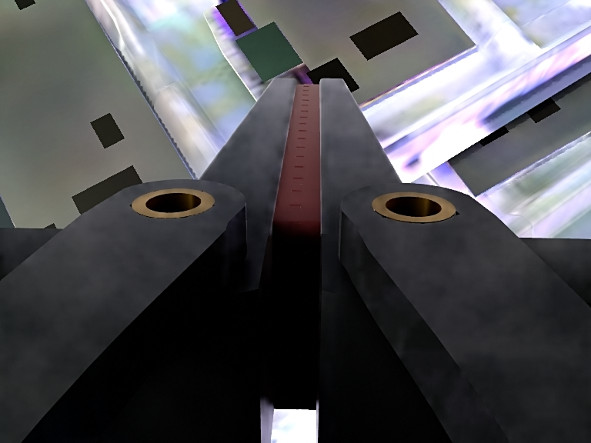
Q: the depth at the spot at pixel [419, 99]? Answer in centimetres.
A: 15.4cm
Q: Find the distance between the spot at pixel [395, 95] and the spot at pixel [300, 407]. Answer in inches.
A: 4.1in
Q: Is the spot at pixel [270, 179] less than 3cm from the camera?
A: No
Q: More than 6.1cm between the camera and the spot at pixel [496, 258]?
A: No
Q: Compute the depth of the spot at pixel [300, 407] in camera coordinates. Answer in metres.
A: 0.065m
